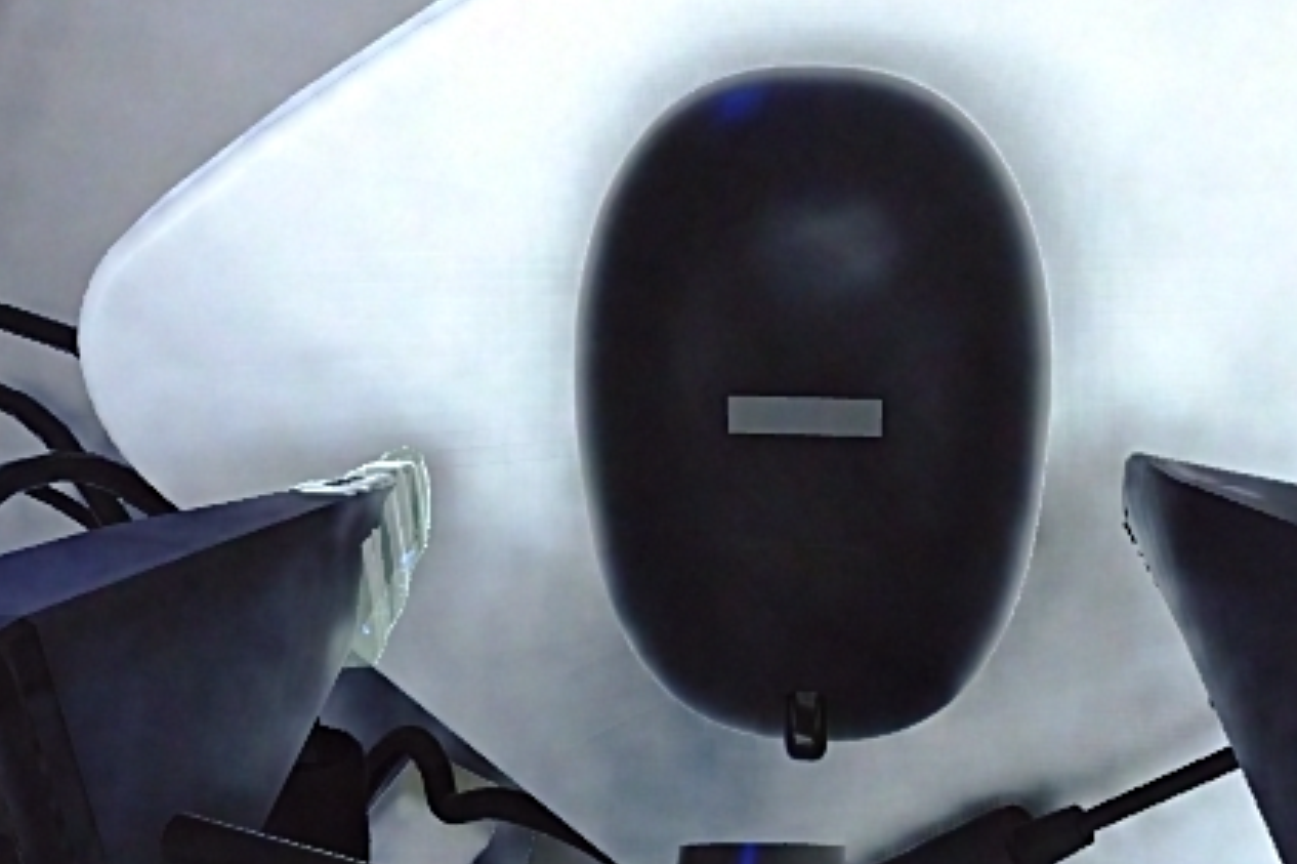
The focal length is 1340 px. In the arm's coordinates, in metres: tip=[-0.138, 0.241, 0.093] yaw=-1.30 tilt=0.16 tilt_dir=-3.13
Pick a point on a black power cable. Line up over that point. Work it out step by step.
Black power cable: pixel (1009, 840)
Where the gripper would land: (780, 382)
Gap right in the image ≈ 0.037 m
Gap up in the image ≈ -0.083 m
Image right, in the arm's axes = (cos(yaw), sin(yaw)) = (cos(-1.30), sin(-1.30)) = (0.267, -0.964)
Image up, in the arm's axes = (-sin(yaw), cos(yaw)) = (0.964, 0.267)
Move = gap right × image right + gap up × image up = 0.037 × (0.267, -0.964) + (-0.083) × (0.964, 0.267) = (-0.070, -0.058) m
New position = tip + move = (-0.138, 0.241) + (-0.070, -0.058) = (-0.208, 0.183) m
Distance to move = √((-0.070)² + (-0.058)²) = 0.091 m
Lined up before moving (within 0.02 m)? 0.091 ≥ 0.02, so no
